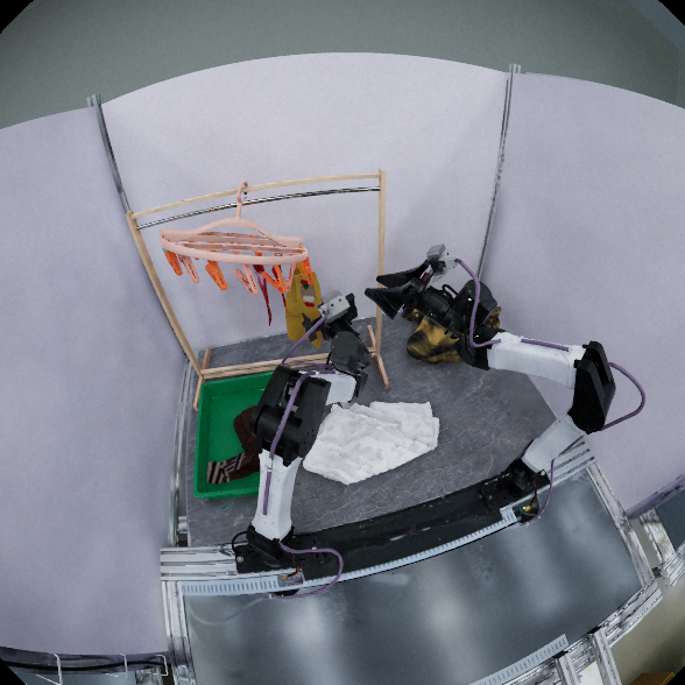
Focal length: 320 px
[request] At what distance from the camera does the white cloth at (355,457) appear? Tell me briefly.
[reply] It's roughly 75.9cm from the lens.
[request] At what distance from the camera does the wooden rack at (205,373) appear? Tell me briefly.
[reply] It's roughly 98.6cm from the lens.
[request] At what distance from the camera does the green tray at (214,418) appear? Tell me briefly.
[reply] It's roughly 89.9cm from the lens.
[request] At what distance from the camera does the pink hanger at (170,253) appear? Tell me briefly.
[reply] It's roughly 56.1cm from the lens.
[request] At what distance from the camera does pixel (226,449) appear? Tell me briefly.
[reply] It's roughly 82.5cm from the lens.
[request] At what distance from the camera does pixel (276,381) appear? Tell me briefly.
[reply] It's roughly 49.6cm from the lens.
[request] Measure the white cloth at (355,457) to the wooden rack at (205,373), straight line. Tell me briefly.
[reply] Estimated: 56.4cm.
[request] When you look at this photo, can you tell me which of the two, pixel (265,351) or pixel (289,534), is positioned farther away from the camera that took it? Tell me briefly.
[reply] The farther one is pixel (265,351).
